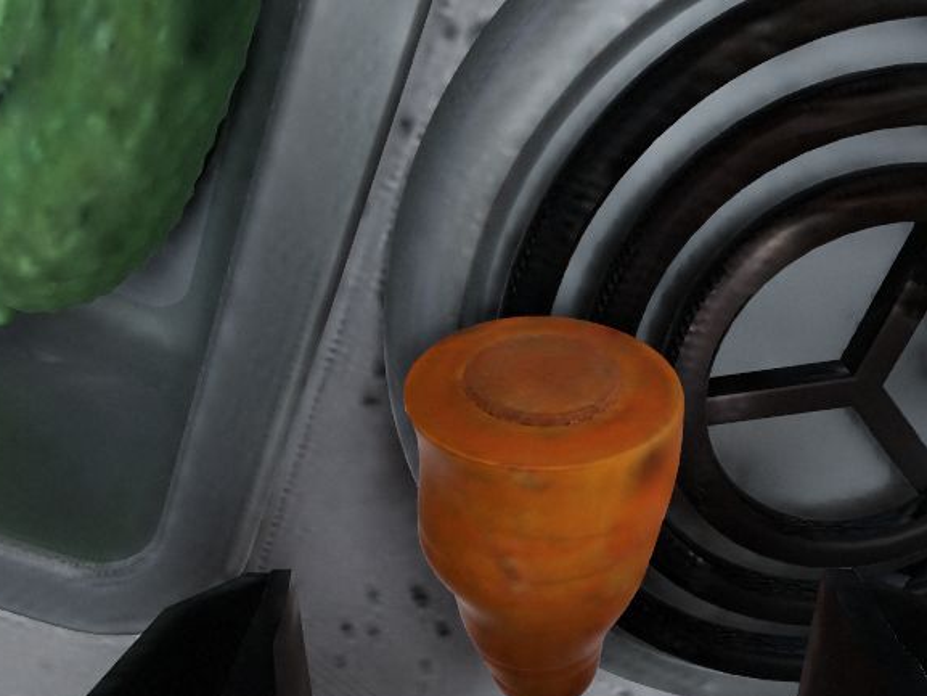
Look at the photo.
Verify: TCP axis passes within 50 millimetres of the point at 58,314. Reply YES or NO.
NO

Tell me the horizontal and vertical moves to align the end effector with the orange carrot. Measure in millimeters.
right: 3, up: 19

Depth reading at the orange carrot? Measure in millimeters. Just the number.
95

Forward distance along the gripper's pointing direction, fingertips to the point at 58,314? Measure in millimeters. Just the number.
121

